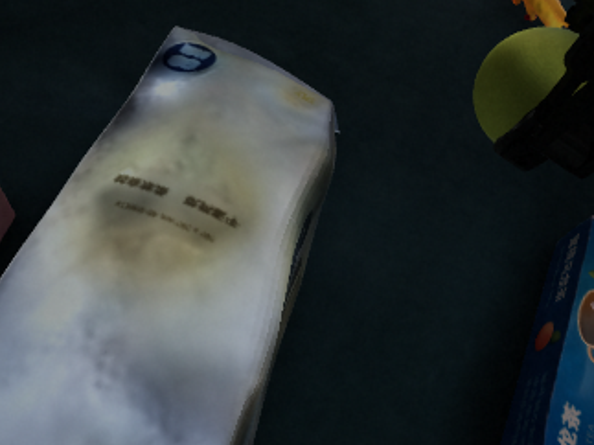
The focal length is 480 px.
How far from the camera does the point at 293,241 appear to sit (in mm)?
219

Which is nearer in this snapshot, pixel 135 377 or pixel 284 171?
pixel 135 377

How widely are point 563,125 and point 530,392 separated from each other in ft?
0.585

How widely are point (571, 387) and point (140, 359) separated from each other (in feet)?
0.711

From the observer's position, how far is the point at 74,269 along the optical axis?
0.624 feet

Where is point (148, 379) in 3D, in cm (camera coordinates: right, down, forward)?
(-4.7, 5.0, 17.3)

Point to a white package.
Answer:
(206,245)

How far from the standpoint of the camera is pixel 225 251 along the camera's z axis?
19.4 centimetres

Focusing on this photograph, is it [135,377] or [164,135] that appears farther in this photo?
[164,135]

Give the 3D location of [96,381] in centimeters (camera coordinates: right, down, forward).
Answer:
(-6.3, 5.0, 17.1)

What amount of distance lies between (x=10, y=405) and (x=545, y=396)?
0.238m

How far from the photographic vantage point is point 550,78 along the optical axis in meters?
0.191

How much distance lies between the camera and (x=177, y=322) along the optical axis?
7.20 inches

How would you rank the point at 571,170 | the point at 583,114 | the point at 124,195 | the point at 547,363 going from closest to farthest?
the point at 583,114 → the point at 571,170 → the point at 124,195 → the point at 547,363

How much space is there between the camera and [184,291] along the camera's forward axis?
0.186m

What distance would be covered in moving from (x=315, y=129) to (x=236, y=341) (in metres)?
0.109

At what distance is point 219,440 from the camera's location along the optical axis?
17.1 cm

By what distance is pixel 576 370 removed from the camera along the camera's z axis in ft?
0.839
